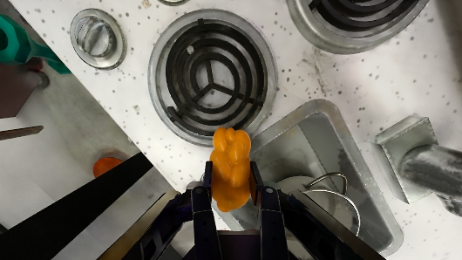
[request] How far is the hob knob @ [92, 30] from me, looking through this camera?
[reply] approximately 15.1 cm
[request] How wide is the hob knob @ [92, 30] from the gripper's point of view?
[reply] approximately 3.6 cm
